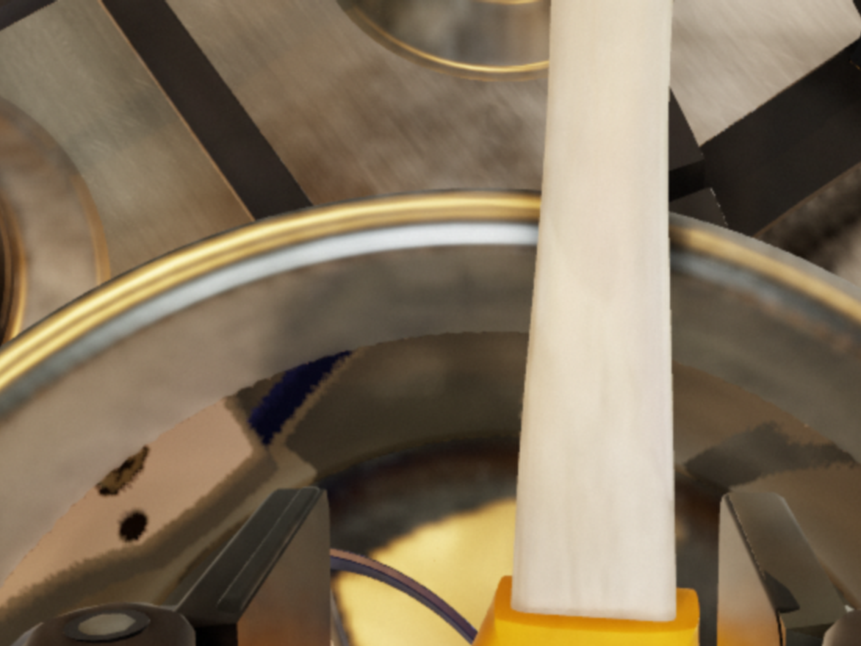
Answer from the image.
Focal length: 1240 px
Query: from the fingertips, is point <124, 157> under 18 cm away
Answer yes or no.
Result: No
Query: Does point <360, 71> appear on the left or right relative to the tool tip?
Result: Point <360, 71>? left.
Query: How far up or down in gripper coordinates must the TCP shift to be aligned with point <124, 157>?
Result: Shift 3.9 cm up.
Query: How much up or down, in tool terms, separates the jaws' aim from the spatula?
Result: It's 2.5 cm up.
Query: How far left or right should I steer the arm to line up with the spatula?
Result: Looks like 0.8 cm right.
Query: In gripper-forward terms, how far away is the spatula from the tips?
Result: That'd be 1.1 cm.
